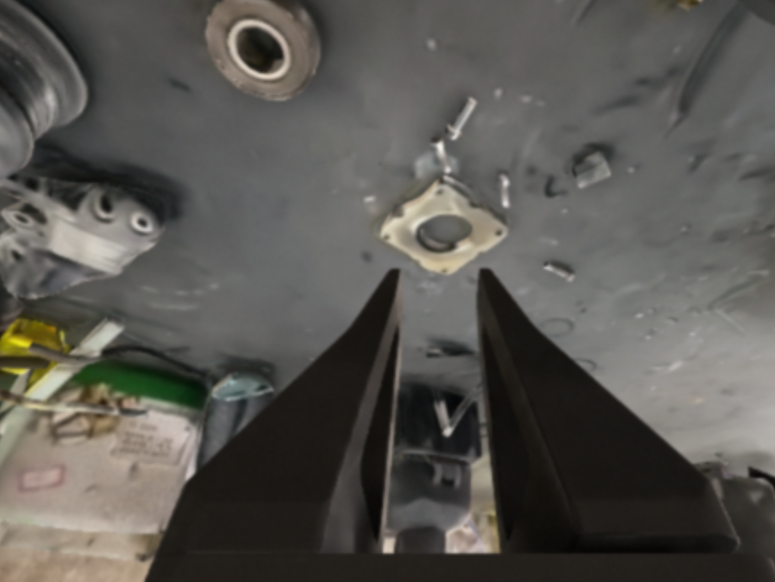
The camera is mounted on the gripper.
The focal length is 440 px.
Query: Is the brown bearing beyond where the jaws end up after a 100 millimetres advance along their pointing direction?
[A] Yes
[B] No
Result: [B]
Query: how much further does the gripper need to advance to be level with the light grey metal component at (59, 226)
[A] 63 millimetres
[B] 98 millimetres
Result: [A]
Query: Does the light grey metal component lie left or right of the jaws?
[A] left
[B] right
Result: [A]
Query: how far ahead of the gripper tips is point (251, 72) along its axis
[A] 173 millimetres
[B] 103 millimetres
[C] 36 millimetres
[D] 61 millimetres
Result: [D]
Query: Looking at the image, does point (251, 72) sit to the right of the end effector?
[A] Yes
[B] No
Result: [B]
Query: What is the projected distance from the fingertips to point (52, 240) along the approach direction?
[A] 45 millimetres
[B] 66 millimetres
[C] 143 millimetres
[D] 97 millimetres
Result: [B]
